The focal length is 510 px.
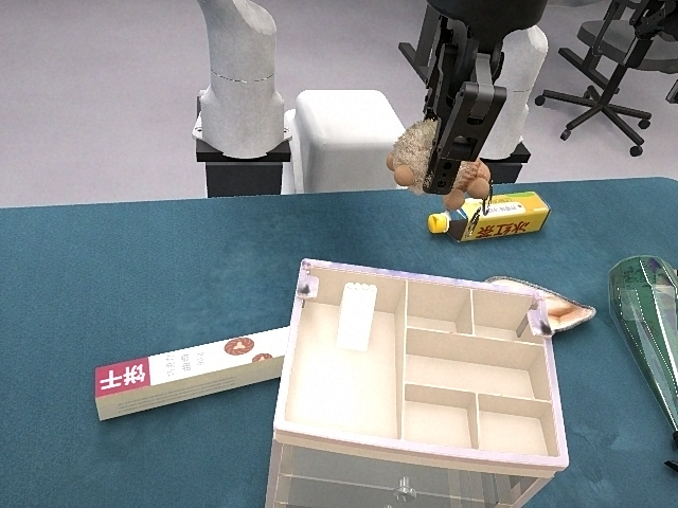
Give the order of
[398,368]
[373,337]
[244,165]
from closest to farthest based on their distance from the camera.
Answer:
[398,368], [373,337], [244,165]

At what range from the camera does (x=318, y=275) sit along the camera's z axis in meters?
0.434

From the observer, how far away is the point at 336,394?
1.296 ft

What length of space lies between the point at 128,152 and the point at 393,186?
4.664ft

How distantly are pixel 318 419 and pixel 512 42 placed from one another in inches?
30.63

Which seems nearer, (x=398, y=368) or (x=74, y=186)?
(x=398, y=368)

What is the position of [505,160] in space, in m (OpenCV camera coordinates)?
(0.345, -0.194, 1.057)

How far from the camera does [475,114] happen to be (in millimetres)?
303

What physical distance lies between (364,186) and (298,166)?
0.150 m

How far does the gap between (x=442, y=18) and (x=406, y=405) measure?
29.5cm

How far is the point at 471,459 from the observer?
0.358m

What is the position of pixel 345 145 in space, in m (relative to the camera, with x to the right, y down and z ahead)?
(0.014, -0.215, 1.010)

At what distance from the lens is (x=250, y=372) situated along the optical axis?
59.7 centimetres

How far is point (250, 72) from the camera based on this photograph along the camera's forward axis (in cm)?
83.1

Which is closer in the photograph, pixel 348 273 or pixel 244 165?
pixel 348 273

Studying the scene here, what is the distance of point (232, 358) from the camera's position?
23.08 inches

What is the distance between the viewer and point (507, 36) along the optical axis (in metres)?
0.887
